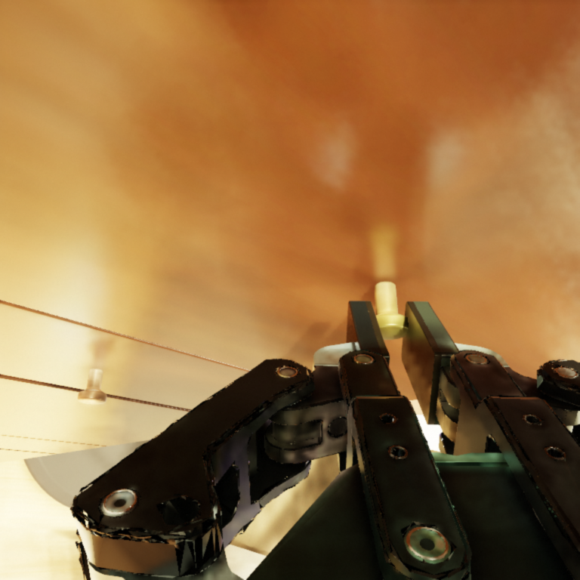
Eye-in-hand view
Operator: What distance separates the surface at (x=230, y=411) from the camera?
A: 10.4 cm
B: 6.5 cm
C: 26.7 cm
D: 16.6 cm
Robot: A
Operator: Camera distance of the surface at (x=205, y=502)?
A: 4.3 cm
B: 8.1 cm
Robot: B
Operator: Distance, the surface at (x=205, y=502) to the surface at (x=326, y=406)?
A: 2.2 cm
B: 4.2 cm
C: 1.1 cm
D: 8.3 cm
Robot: B
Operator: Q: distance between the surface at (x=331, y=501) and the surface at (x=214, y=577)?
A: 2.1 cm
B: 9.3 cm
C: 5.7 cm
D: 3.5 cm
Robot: A
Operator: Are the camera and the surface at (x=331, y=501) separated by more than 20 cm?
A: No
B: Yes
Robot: A
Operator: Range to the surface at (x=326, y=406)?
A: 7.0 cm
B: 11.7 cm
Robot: B
